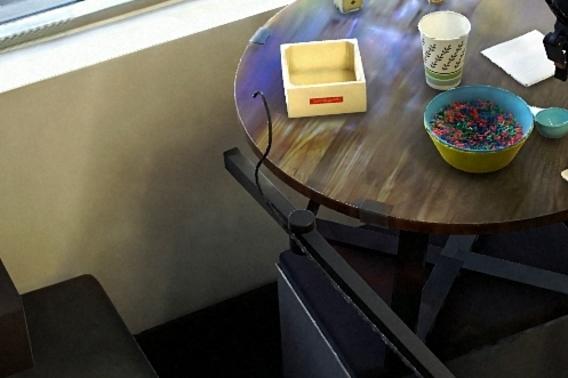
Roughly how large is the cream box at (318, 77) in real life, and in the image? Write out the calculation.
Actual size ≈ 13.5 cm
Opposite edges: (283, 81), (364, 74)
Size in the image = √((364 - 283)² + (81 - 74)²) = 81 px
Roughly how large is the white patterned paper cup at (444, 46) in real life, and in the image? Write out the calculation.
Actual size ≈ 13.3 cm
Opposite edges: (444, 11), (444, 89)
Size in the image = 89 - 11 = 78 px
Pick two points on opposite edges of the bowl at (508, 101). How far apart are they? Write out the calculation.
Actual size ≈ 17.5 cm
Opposite edges: (424, 119), (533, 119)
Size in the image = 533 - 424 = 109 px
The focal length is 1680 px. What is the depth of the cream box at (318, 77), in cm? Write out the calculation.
Distance = focal length × actual size / size in the image = 1680 × 13.5 / 81 = 280.0 cm
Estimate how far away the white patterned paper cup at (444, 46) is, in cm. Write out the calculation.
Distance = focal length × actual size / size in the image = 1680 × 13.3 / 78 = 286.5 cm
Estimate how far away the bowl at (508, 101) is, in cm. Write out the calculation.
Distance = focal length × actual size / size in the image = 1680 × 17.5 / 109 = 269.7 cm
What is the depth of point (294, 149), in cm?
274.0
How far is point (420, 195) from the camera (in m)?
2.640
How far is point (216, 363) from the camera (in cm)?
380.9
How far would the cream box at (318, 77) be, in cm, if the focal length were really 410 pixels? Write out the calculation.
Distance = focal length × actual size / size in the image = 410 × 13.5 / 81 = 68.3 cm
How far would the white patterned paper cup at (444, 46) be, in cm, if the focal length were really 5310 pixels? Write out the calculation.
Distance = focal length × actual size / size in the image = 5310 × 13.3 / 78 = 905.4 cm
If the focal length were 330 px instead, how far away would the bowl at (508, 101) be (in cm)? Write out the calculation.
Distance = focal length × actual size / size in the image = 330 × 17.5 / 109 = 53.0 cm
